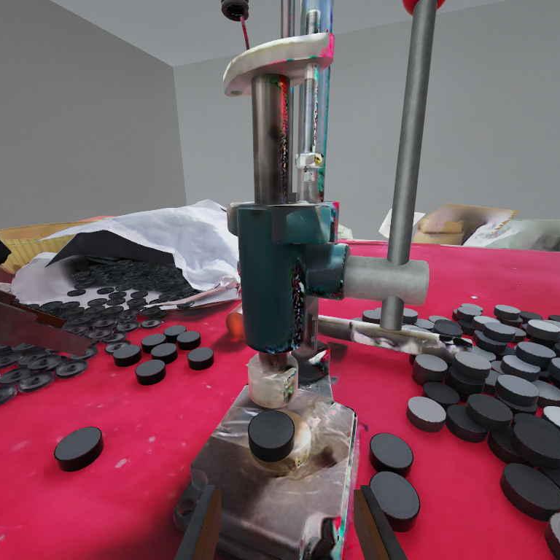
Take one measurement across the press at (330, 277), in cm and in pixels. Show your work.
True span ≈ 11.4 cm
Edges: (237, 269), (428, 287)
Span in pixels = √((428 − 237)² + (287 − 269)²) = 192 px
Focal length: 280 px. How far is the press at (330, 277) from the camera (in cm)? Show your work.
Depth = focal length × true span / span in pixels = 280 × 11.4 / 192 = 16.6 cm
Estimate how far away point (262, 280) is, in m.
0.164
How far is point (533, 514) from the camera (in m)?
0.197
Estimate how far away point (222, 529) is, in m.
0.181
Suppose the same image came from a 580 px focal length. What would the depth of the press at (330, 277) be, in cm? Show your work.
Depth = focal length × true span / span in pixels = 580 × 11.4 / 192 = 34.4 cm
